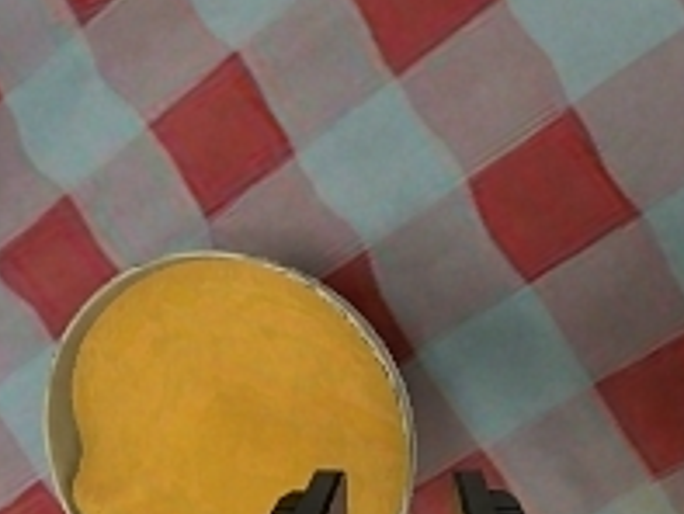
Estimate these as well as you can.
A straight line from the surface at 369,168 to the surface at 407,123 would be 20 millimetres long.
The distance between the lens and the surface at 366,432 is 201 millimetres.
In camera coordinates, the surface at 432,196 has a depth of 242 millimetres.
Comparing how far the surface at 581,404 and the surface at 130,102 are from the camera, the farther is the surface at 130,102.
The distance from the camera to the surface at 43,32 comes out to 285 millimetres.
